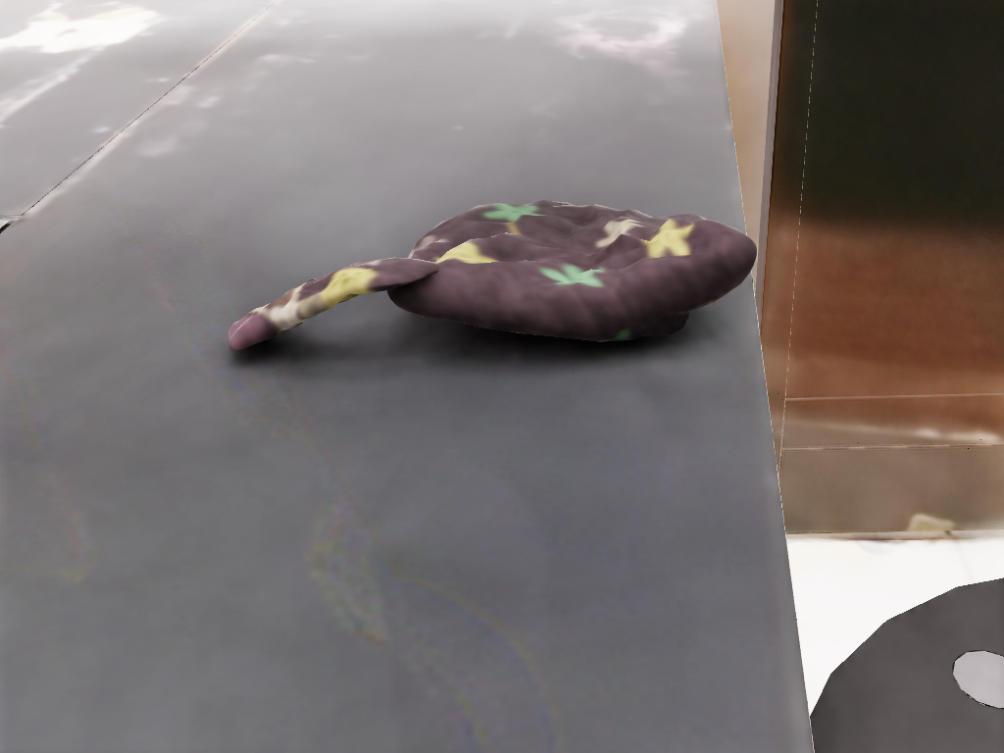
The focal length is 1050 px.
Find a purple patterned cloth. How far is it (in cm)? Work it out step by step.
Location: (483, 282)
Endpoints: (320, 276), (752, 267)
Size in the image = √((752 - 320)² + (276 - 267)²) = 432 px
True size ≈ 7.7 cm
Depth = focal length × true size / size in the image = 1050 × 7.7 / 432 = 18.7 cm
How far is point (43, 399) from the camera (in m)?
0.191
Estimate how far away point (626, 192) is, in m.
0.259
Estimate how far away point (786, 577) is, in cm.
14.8
